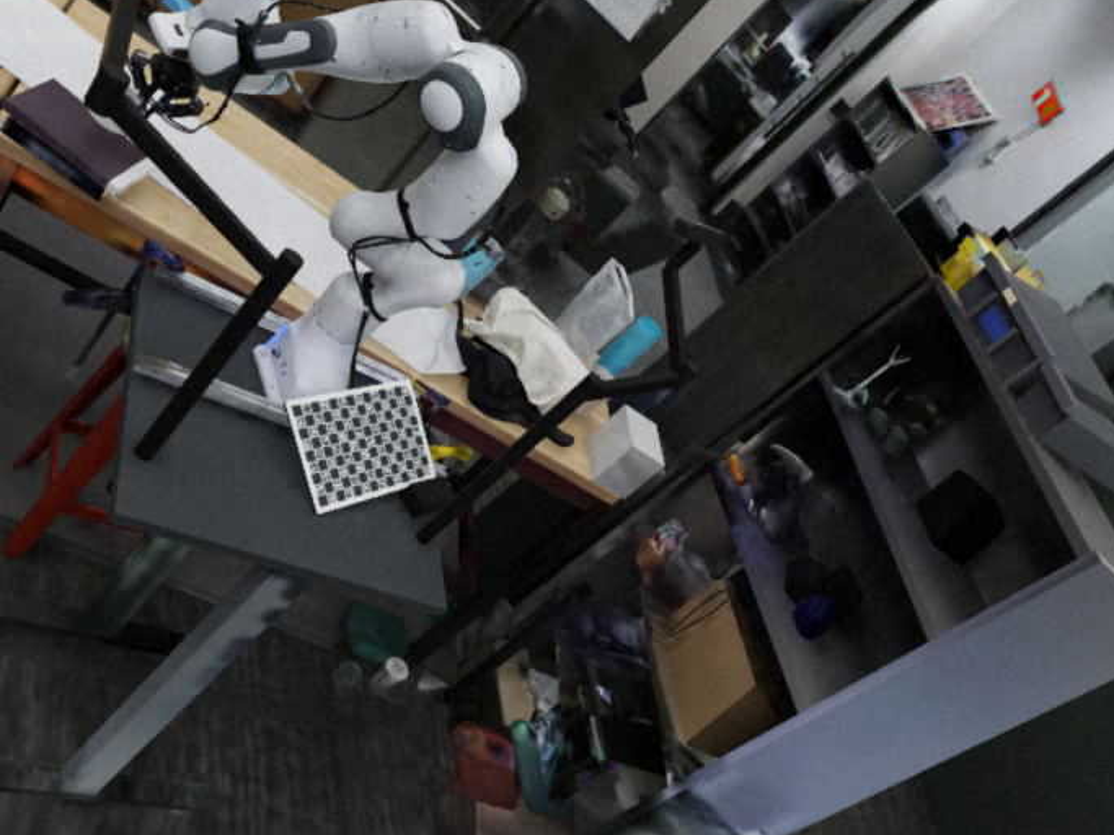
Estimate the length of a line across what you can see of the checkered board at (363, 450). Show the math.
Actual span ≈ 20.0 cm
Edges: (346, 389), (376, 496)
Span in pixels = √((376 − 346)² + (496 − 389)²) = 111 px
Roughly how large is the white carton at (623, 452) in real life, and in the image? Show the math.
Actual span ≈ 19.6 cm
Edges: (600, 426), (647, 479)
Span in pixels = √((647 − 600)² + (479 − 426)²) = 71 px
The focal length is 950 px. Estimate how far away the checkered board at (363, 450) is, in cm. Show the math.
Distance = focal length × actual span ÷ span in pixels = 950 × 20.0 ÷ 111 = 171.2 cm
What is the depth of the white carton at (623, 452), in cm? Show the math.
Distance = focal length × actual span ÷ span in pixels = 950 × 19.6 ÷ 71 = 262.3 cm
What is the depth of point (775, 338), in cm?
276.3
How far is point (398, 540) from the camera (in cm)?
178.4
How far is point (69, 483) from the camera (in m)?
2.179
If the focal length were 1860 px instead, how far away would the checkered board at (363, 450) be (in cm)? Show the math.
Distance = focal length × actual span ÷ span in pixels = 1860 × 20.0 ÷ 111 = 335.1 cm
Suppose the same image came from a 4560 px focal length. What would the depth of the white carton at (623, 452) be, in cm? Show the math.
Distance = focal length × actual span ÷ span in pixels = 4560 × 19.6 ÷ 71 = 1258.8 cm
